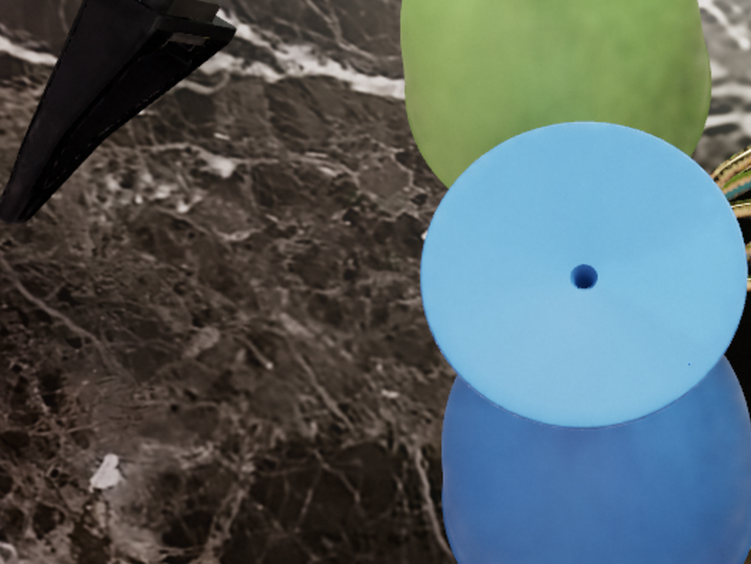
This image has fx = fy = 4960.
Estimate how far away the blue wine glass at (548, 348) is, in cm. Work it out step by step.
True span ≈ 6.6 cm
Edge pixels: (443, 354), (732, 338)
Apparent span = sqrt((732 - 443)^2 + (354 - 338)^2) = 289 px
Depth = focal length * true span / apparent span = 4960 * 6.6 / 289 = 113.3 cm
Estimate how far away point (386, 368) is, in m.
1.458
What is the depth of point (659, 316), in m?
1.137
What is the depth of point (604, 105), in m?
1.265
